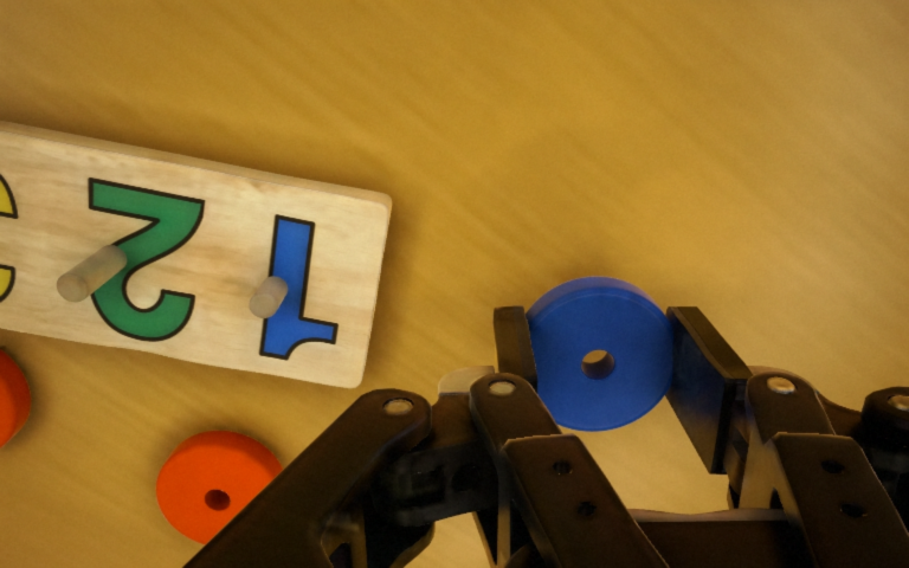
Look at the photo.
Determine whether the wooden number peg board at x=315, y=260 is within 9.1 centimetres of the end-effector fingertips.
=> yep
